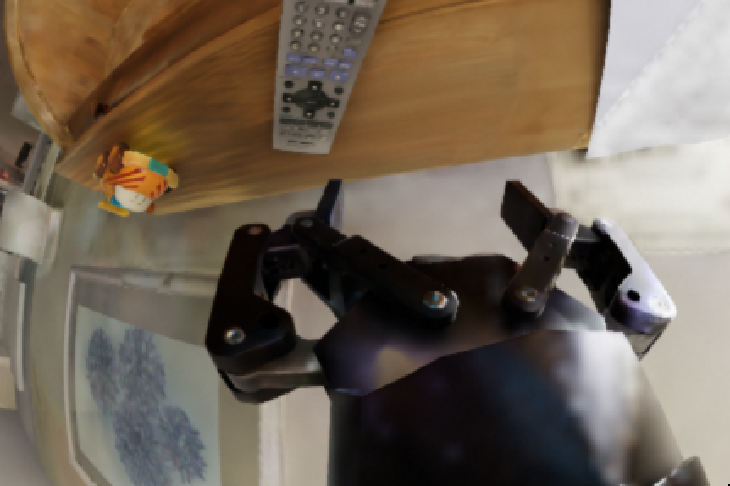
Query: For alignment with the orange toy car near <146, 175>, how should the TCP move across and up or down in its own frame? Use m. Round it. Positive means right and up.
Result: [-0.25, -0.04]
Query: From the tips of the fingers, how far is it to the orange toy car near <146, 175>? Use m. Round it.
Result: 0.27
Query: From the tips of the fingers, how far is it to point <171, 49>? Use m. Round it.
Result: 0.24
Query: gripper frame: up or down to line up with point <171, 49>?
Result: up
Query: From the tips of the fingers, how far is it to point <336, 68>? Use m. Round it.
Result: 0.09
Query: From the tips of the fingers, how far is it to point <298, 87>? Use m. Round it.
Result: 0.10
